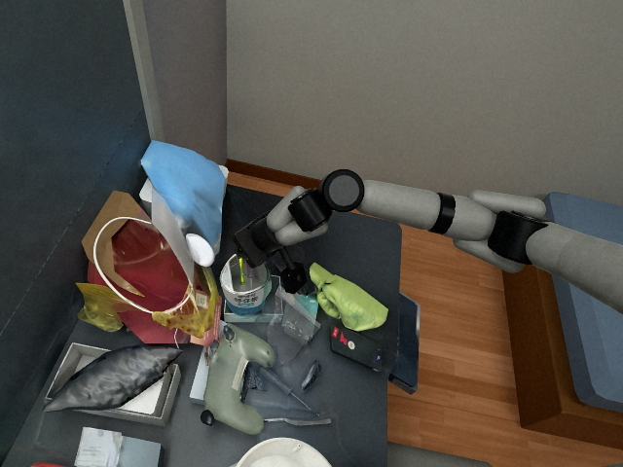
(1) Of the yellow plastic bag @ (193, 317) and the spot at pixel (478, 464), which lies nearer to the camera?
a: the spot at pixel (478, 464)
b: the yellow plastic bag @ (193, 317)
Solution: b
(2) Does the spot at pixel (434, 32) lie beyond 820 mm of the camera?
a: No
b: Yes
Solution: b
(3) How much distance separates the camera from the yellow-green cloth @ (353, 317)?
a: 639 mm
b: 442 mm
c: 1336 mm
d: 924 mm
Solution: d
